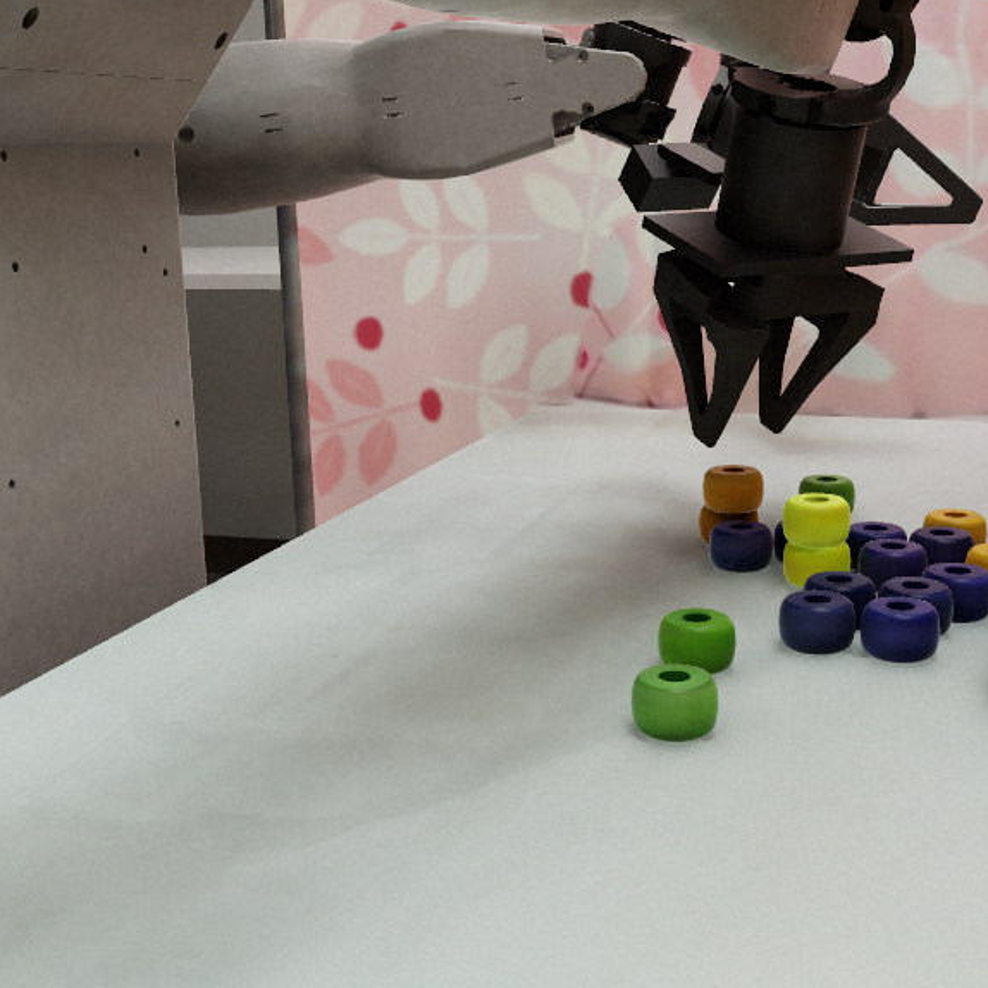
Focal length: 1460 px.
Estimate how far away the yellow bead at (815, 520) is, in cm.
61.0
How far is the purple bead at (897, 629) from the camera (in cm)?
52.4
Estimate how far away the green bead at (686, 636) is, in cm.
52.3
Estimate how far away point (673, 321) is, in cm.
67.0
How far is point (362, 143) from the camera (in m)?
0.887
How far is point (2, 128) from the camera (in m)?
0.586
